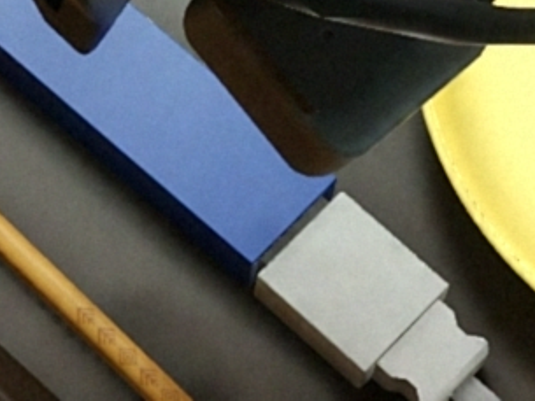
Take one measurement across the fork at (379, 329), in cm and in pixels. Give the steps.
Physical size ≈ 3.2 cm
Edge pixels: (341, 372), (432, 271)
Size in the image = sqrt((432 - 341)^2 + (372 - 271)^2) = 136 px
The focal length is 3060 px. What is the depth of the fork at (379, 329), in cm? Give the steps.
Distance = focal length * physical size / size in the image = 3060 * 3.2 / 136 = 72.0 cm
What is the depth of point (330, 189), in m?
0.717
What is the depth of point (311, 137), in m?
0.547
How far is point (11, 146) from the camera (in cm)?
72.9
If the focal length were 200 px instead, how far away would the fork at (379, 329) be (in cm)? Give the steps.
Distance = focal length * physical size / size in the image = 200 * 3.2 / 136 = 4.7 cm
